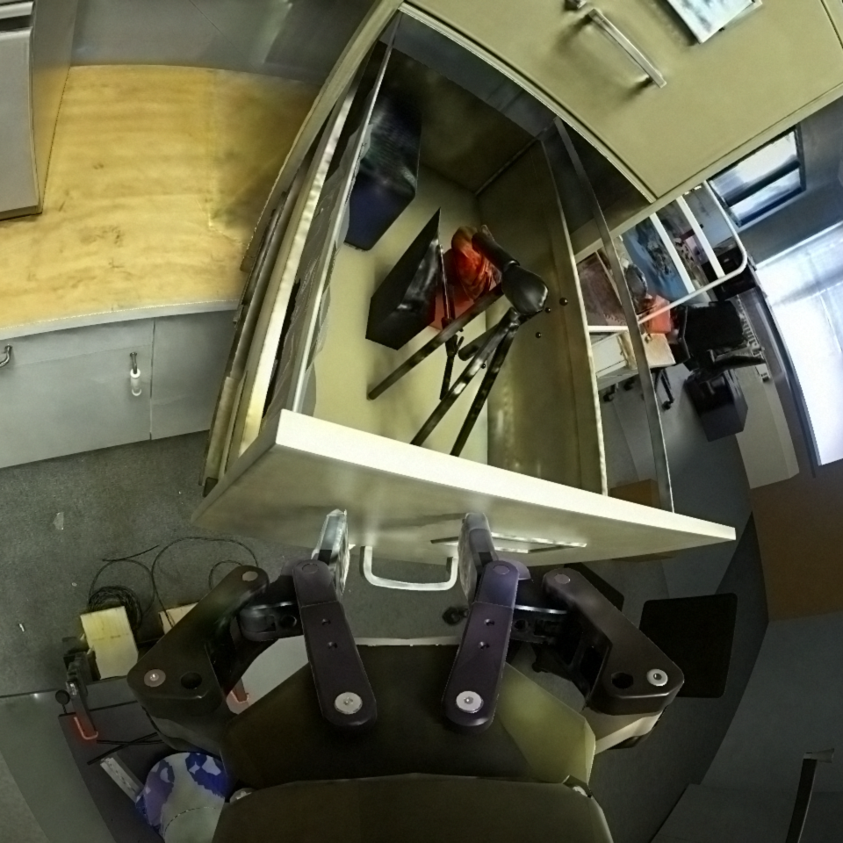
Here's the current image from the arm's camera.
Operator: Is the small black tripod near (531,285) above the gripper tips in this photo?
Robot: Yes.
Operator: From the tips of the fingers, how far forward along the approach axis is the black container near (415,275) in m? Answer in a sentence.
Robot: Projected onto the approach axis, the distance from the fingertips to the black container near (415,275) comes to 0.296 m.
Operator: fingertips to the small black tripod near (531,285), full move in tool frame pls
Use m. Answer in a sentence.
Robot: Using the gripper's own axes, the move from the fingertips to the small black tripod near (531,285) is 0.095 m to the right, 0.103 m up and 0.156 m forward.
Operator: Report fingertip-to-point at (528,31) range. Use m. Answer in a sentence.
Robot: Distance from the claw tips to the point at (528,31) is estimated at 0.403 m.
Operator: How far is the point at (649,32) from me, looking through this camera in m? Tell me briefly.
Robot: The point at (649,32) sits 0.226 m from the camera.
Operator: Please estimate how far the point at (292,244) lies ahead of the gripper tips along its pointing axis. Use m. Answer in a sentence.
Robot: Moving straight along its axis, the tool tip reaches the level of the point at (292,244) after 0.144 m.
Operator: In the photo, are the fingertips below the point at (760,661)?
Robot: No.
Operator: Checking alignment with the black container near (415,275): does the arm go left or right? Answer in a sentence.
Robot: To bring the tool in line with the black container near (415,275), nudge it right.
